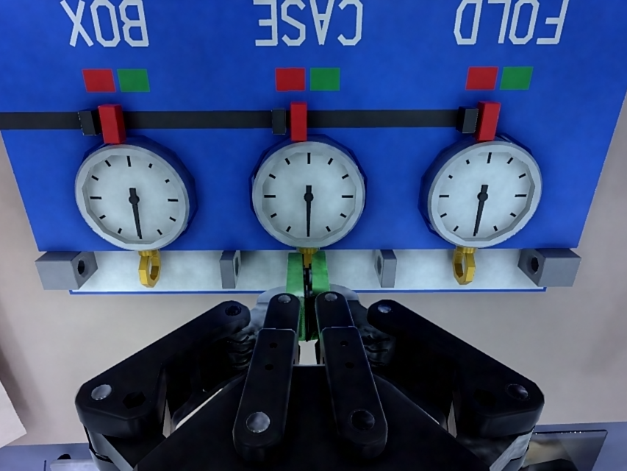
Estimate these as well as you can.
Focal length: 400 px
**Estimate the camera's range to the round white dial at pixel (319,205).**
Roughly 16.6 centimetres.

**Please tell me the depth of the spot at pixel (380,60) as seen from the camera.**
Roughly 14.8 centimetres.

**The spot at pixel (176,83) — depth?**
Roughly 14.9 centimetres.

